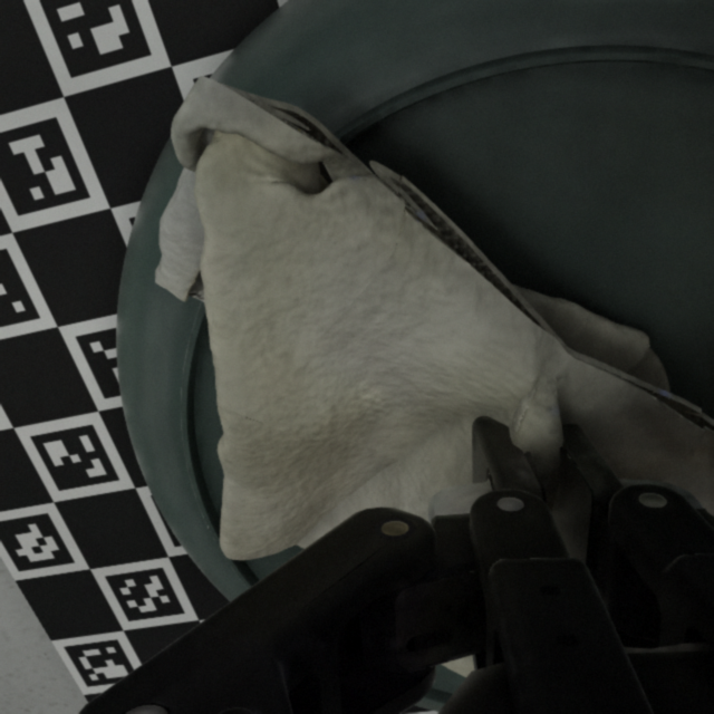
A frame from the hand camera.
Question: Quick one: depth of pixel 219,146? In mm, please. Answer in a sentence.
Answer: Looking through the camera, pixel 219,146 is about 136 millimeters away.

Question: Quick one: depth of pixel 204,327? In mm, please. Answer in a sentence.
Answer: Looking through the camera, pixel 204,327 is about 200 millimeters away.

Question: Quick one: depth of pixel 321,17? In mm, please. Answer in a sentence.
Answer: Looking through the camera, pixel 321,17 is about 176 millimeters away.

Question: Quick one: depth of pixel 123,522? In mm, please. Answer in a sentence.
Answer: Looking through the camera, pixel 123,522 is about 277 millimeters away.

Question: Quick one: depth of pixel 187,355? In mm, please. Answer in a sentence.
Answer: Looking through the camera, pixel 187,355 is about 200 millimeters away.

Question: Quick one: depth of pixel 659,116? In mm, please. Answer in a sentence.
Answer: Looking through the camera, pixel 659,116 is about 168 millimeters away.

